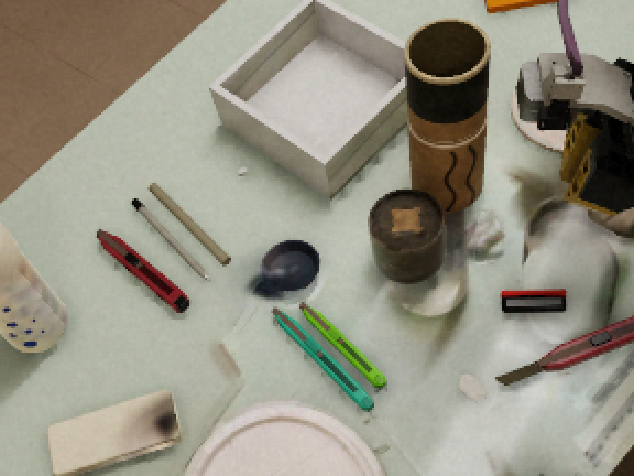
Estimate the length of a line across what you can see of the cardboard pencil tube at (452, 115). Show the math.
Physical span ≈ 6.4 cm
Endpoints: (407, 115), (485, 115)
Span in pixels = 485 - 407 = 78 px
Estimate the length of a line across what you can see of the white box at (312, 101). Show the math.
Physical span ≈ 17.4 cm
Endpoints: (261, 151), (386, 31)
Span in pixels = sqrt((386 - 261)^2 + (151 - 31)^2) = 173 px
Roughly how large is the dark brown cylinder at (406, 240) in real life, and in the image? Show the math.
Physical span ≈ 8.6 cm
Endpoints: (404, 189), (409, 284)
Span in pixels = sqrt((409 - 404)^2 + (284 - 189)^2) = 95 px
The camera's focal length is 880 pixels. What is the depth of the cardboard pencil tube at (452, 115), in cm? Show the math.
Distance = focal length * physical span / span in pixels = 880 * 6.4 / 78 = 72.2 cm
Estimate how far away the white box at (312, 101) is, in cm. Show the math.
Distance = focal length * physical span / span in pixels = 880 * 17.4 / 173 = 88.5 cm
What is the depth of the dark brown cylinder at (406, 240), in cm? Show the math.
Distance = focal length * physical span / span in pixels = 880 * 8.6 / 95 = 79.7 cm
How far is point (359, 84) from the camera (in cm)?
92.8
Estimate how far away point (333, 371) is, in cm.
77.7
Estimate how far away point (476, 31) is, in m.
0.70
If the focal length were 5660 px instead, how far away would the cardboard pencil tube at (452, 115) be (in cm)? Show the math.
Distance = focal length * physical span / span in pixels = 5660 * 6.4 / 78 = 464.4 cm
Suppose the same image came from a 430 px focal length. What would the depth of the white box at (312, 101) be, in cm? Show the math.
Distance = focal length * physical span / span in pixels = 430 * 17.4 / 173 = 43.2 cm
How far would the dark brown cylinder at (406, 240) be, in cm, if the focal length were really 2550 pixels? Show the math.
Distance = focal length * physical span / span in pixels = 2550 * 8.6 / 95 = 230.8 cm
